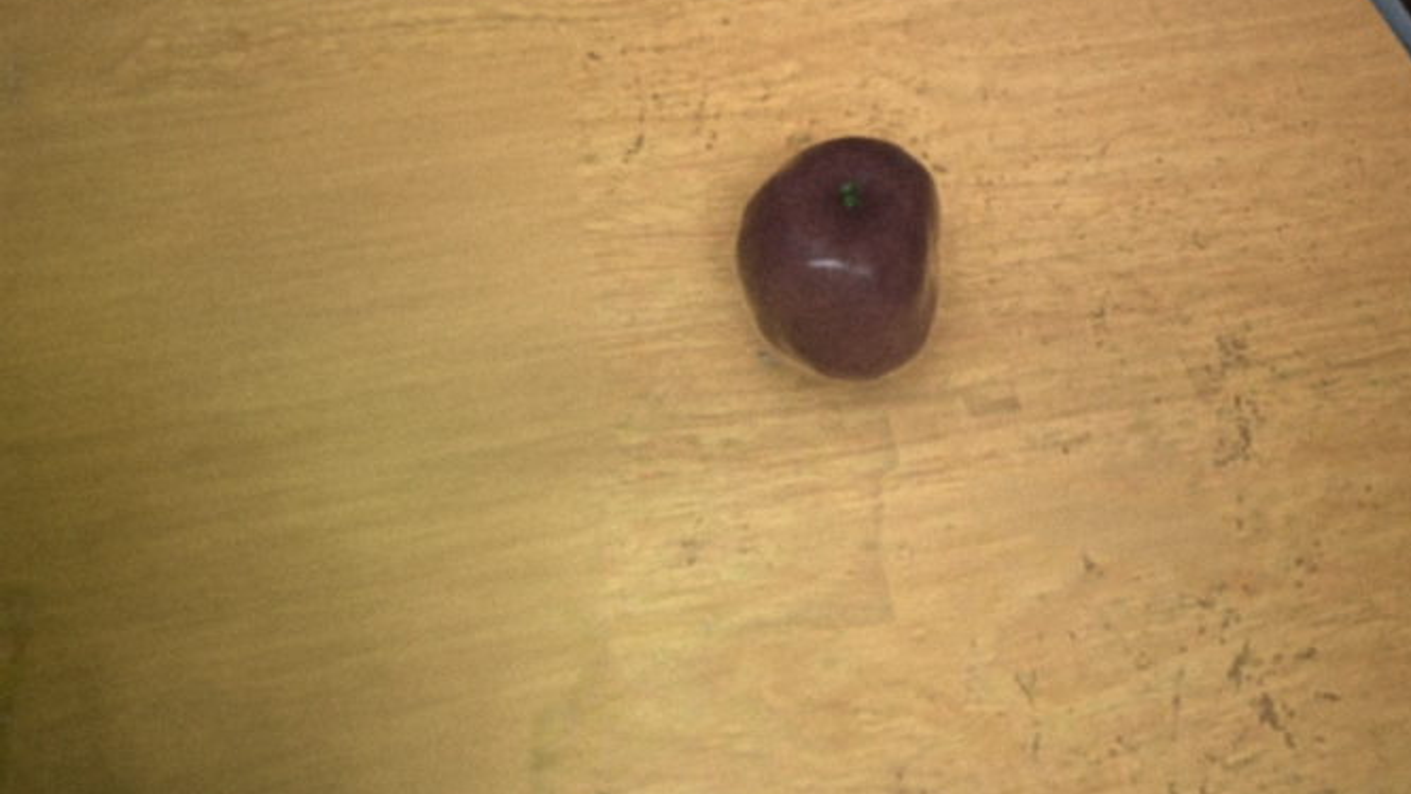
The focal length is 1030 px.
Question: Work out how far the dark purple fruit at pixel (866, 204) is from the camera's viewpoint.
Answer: 26.3cm

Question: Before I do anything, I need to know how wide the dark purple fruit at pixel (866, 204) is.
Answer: 5.5cm

